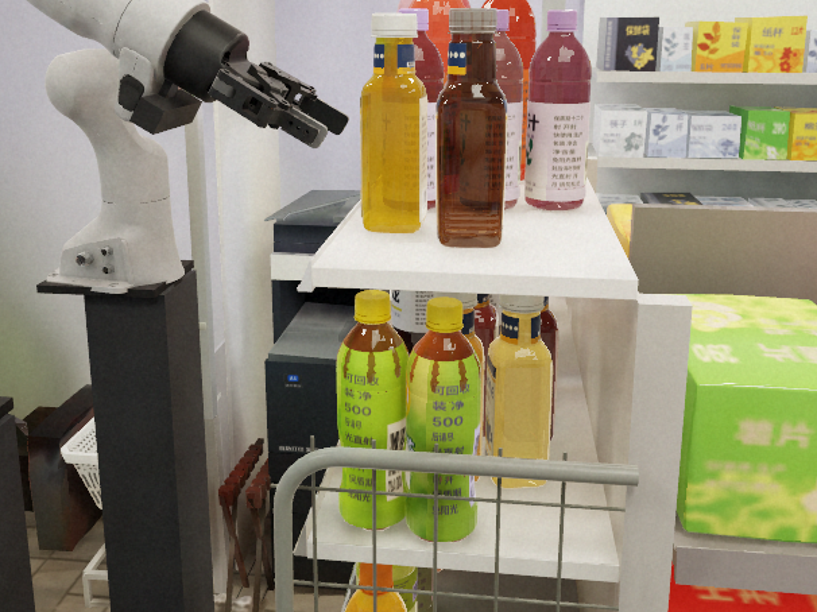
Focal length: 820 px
Lengthwise, the yellow tea bottle at [397, 112] comes in at around 17.8 centimeters.
The physical length of the reddish-brown tea bottle at [472, 186] comes to roughly 18.1 centimeters.
The camera's distance to the reddish-brown tea bottle at [472, 186] comes out to 69.3 centimeters.
